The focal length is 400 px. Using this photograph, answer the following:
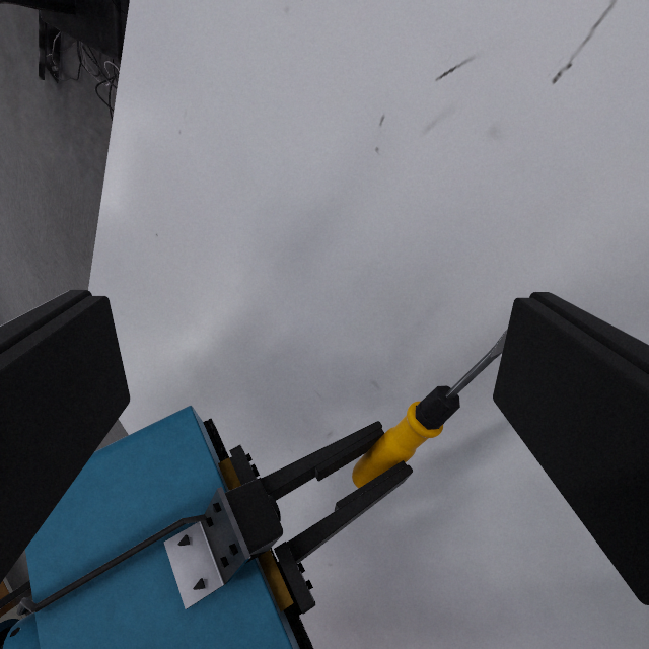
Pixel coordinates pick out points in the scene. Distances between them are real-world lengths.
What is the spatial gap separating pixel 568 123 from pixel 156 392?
566 mm

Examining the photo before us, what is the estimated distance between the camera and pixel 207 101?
318 millimetres

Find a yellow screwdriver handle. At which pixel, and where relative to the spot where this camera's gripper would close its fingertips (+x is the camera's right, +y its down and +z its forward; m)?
(376, 457), offset (0.030, 0.066, 0.137)

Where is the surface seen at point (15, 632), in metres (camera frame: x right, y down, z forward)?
(-0.124, 0.123, 0.159)

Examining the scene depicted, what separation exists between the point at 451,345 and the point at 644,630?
0.202m

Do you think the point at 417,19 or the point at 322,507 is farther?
the point at 322,507

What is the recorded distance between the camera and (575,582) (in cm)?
25.4

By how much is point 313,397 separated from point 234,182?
19.6 centimetres

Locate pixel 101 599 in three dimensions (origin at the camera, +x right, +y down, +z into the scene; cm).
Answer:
(-8.9, 11.0, 15.9)

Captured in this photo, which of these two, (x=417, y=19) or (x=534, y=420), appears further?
(x=417, y=19)

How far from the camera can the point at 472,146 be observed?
0.208 m

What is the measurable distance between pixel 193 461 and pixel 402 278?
165mm

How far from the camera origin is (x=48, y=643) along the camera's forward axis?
0.151 metres

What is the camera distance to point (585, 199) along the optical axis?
0.607 feet

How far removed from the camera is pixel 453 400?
0.180 metres

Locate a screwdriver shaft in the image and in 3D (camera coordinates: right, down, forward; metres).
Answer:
[449,402], at (0.056, 0.035, 0.178)

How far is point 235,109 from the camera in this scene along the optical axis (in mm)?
302

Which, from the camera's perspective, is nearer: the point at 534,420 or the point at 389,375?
the point at 534,420

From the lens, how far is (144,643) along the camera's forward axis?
15.2 centimetres
